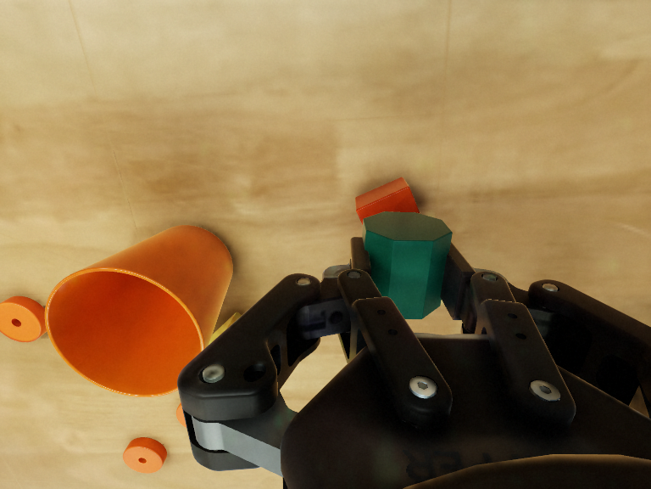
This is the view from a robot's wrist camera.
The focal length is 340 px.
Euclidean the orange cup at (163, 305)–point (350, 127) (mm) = 170
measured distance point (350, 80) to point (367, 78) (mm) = 10
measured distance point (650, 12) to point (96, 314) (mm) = 335
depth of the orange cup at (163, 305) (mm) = 234
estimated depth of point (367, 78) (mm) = 192
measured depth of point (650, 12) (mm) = 175
